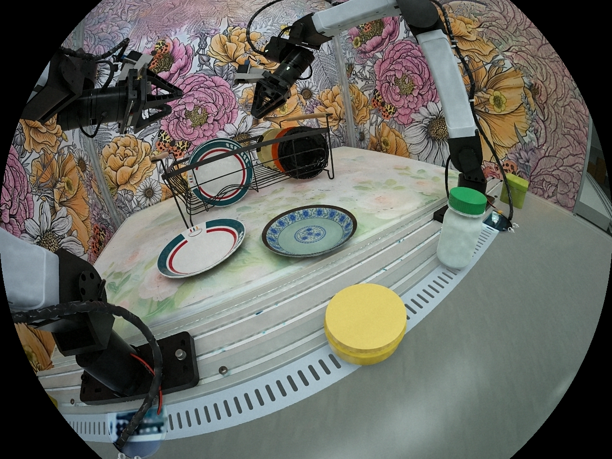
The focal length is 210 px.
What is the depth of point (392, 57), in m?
0.594
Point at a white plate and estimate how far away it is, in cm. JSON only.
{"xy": [219, 244], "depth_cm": 35.8}
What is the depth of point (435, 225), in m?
0.316
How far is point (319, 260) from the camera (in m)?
0.290
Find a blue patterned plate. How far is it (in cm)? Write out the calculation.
Pixel: (334, 231)
Edge pixels: (262, 240), (357, 221)
Size in pixels = sqrt((357 - 262)**2 + (240 - 221)**2) = 97 px
Real size ~ 15.1 cm
Depth = focal length * real size / size in pixels = 210 * 15.1 / 97 = 32.7 cm
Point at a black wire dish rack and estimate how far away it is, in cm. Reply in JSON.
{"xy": [319, 115], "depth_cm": 53.8}
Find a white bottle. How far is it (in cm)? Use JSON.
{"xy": [455, 233], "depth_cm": 20.1}
